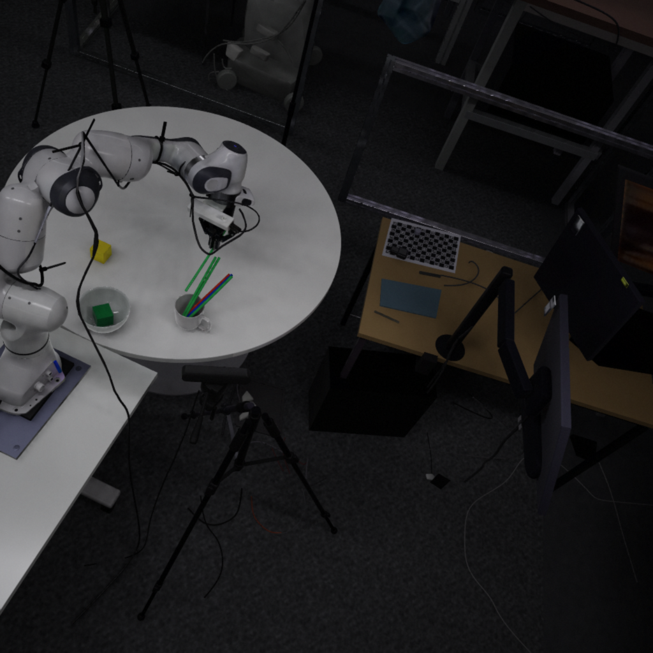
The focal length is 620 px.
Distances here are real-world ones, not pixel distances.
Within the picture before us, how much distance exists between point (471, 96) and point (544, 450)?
72.98 inches

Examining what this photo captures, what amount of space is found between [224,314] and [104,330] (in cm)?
38.8

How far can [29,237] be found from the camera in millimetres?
1408

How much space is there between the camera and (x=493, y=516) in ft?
8.883

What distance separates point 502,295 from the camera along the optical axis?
6.098ft

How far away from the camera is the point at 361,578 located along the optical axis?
2.434m

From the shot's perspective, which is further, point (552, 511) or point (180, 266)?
point (552, 511)

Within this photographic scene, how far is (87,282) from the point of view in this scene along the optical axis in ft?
6.634

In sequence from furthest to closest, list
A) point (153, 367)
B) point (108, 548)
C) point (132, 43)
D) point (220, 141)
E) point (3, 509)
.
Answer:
point (132, 43) > point (153, 367) > point (220, 141) > point (108, 548) > point (3, 509)

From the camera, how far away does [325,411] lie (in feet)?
8.448

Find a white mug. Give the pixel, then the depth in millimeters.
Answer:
(178, 302), 1974 millimeters

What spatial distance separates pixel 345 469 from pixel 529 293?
1.050 m

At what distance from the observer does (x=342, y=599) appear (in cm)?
237.7

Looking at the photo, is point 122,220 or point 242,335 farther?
point 122,220

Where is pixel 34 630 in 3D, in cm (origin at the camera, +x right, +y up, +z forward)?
(-98.0, -101.9, 209.5)

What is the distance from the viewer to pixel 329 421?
265.3 centimetres

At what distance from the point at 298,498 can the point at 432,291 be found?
100.1 cm

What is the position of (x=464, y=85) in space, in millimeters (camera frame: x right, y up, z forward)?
(630, 1101, 2851)
